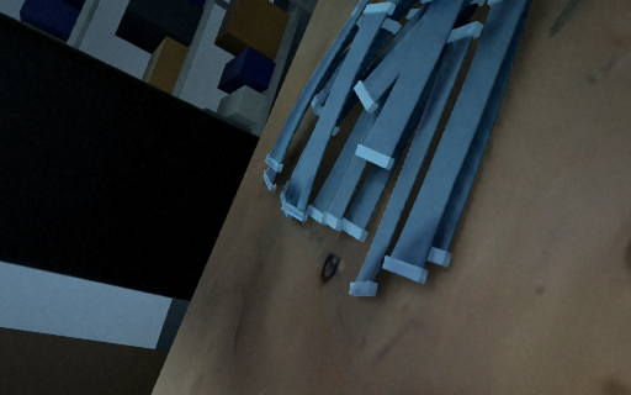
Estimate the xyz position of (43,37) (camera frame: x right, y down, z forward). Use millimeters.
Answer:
(-176, -103, 264)

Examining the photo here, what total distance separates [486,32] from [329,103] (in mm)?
62

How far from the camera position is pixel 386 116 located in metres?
0.129

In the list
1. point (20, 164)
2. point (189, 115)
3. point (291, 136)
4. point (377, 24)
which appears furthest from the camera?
point (189, 115)

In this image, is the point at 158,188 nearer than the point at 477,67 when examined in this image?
No

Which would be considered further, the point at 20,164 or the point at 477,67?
the point at 20,164

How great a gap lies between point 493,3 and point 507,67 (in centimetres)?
2.1

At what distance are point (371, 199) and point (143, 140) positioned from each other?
0.711 feet

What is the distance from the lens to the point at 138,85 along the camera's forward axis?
0.967 feet

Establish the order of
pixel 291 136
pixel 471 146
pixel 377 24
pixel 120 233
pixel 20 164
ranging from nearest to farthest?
pixel 471 146, pixel 377 24, pixel 291 136, pixel 20 164, pixel 120 233

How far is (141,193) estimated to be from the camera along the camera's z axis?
0.294 m

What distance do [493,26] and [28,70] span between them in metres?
0.272

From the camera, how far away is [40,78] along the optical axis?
26.0 centimetres

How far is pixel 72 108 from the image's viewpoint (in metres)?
0.270

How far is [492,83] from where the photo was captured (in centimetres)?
10.8

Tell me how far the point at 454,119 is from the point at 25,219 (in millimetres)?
264

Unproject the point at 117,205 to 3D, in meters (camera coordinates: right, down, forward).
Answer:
(-0.138, 0.006, 0.285)

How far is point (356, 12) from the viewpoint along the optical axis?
16.9cm

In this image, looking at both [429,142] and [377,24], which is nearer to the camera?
[429,142]

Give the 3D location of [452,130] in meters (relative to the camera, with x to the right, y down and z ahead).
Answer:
(0.038, -0.019, 0.113)

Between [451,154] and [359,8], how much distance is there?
0.090 m

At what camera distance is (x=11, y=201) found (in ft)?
0.827

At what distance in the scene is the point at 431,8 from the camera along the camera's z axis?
127mm
